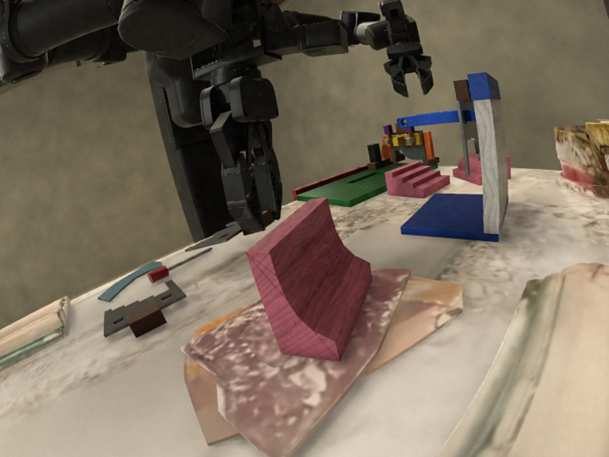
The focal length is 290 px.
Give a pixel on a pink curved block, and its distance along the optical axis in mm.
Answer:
(317, 281), 180 mm

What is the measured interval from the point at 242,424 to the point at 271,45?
305 millimetres

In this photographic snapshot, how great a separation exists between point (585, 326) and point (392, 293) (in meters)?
0.137

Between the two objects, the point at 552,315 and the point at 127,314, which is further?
the point at 127,314

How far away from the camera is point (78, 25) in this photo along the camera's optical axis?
175 mm

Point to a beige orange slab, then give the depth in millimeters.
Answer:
(425, 309), 183 millimeters

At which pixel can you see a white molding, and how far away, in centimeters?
(28, 343), 21.3 centimeters

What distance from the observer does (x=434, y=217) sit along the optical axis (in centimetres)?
31.4

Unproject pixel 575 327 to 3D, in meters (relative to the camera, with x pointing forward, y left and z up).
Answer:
(0.097, -0.137, -0.050)

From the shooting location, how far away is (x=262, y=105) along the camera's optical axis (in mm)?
291

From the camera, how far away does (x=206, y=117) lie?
10.85 inches

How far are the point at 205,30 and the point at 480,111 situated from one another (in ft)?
0.810

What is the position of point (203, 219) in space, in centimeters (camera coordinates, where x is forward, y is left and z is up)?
(78.6, 28.3, 2.5)

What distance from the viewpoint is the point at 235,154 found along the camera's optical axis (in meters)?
0.279

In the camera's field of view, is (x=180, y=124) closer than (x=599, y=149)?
No

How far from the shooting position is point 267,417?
12.6 centimetres

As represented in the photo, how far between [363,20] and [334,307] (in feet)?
3.100

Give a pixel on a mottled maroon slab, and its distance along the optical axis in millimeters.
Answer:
(281, 397), 138 millimeters

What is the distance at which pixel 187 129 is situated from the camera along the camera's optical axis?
683 mm

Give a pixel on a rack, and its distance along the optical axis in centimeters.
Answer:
(489, 209), 23.6 centimeters

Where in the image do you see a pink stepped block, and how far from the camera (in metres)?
(419,182), 0.431 metres

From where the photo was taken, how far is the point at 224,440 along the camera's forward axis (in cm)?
12.0

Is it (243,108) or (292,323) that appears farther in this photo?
(243,108)
